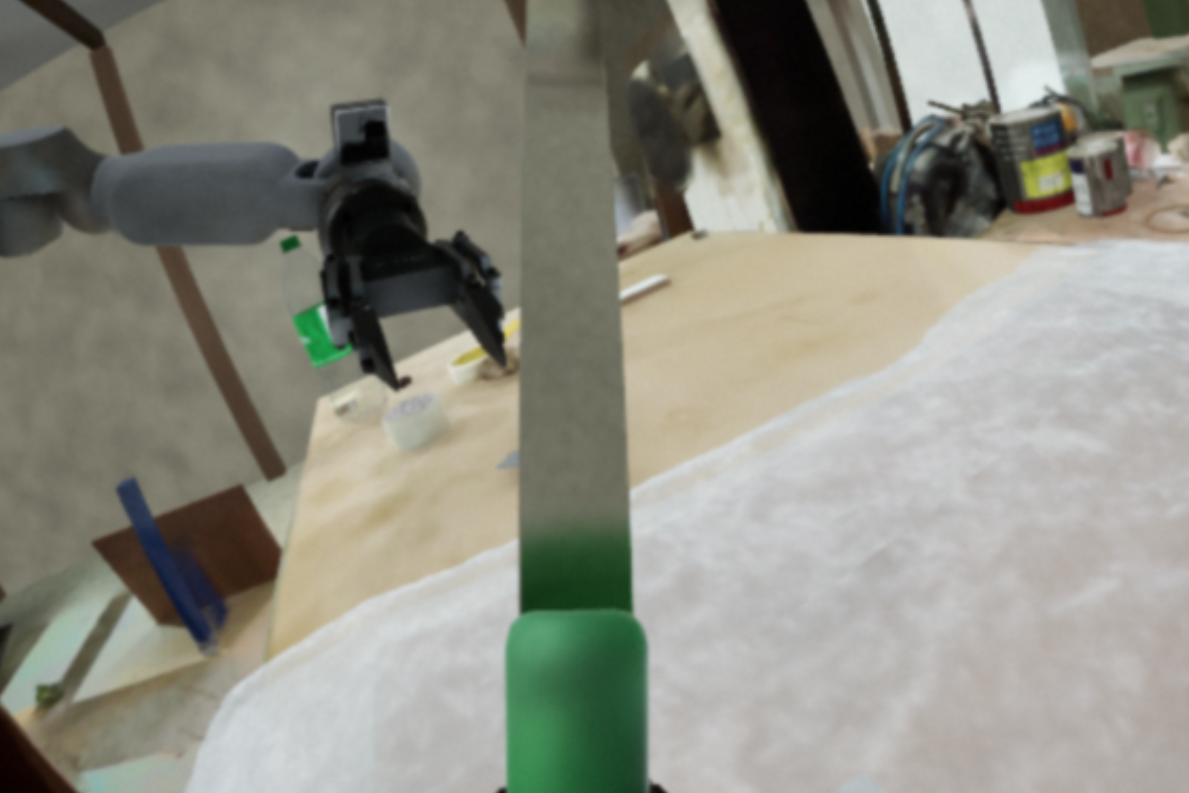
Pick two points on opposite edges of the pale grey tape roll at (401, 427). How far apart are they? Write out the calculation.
Real size: about 7.9 cm
Edges: (389, 436), (443, 409)
Apparent size = sqrt((443 - 389)^2 + (436 - 409)^2) = 60 px
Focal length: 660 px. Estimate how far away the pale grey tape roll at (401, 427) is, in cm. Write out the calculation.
Distance from the camera = focal length * real size / apparent size = 660 * 7.9 / 60 = 86.9 cm
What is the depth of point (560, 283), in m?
0.134
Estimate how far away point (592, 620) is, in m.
0.102
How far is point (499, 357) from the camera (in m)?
0.303
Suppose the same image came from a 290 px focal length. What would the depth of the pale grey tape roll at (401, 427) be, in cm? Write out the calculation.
Distance from the camera = focal length * real size / apparent size = 290 * 7.9 / 60 = 38.2 cm
